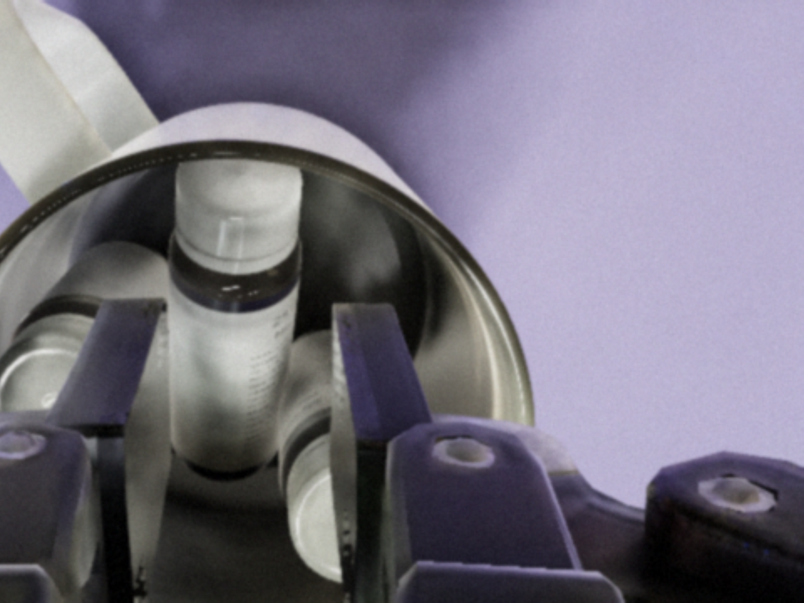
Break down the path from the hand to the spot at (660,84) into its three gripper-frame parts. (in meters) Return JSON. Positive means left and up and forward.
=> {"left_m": -0.088, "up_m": 0.020, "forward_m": 0.117}
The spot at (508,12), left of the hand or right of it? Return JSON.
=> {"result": "right"}
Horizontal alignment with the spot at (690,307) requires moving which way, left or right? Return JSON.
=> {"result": "right"}
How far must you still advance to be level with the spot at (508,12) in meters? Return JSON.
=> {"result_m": 0.118}
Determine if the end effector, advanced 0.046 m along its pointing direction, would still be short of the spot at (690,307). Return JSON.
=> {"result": true}
